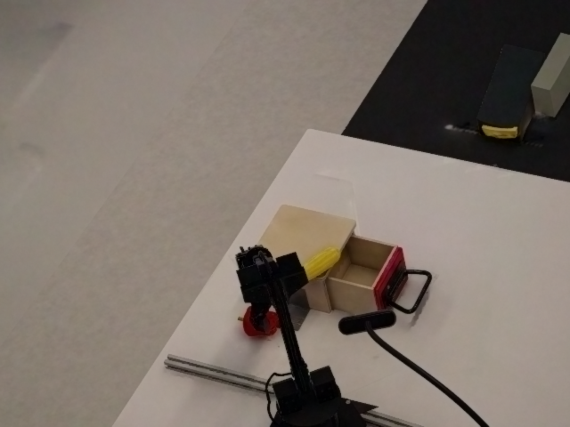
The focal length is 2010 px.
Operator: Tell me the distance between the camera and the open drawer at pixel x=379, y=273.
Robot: about 3.63 meters
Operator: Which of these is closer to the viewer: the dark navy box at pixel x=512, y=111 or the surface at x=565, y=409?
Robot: the surface at x=565, y=409
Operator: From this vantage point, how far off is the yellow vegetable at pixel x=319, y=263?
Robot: about 3.61 meters
